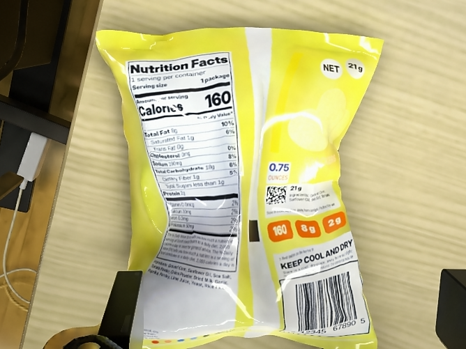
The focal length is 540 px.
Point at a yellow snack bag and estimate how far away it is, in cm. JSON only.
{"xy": [250, 253], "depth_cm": 22.8}
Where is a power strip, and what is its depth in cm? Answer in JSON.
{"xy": [54, 127], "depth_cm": 83.8}
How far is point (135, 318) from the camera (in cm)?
12.8
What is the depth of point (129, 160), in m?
0.27
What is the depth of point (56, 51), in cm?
86.2
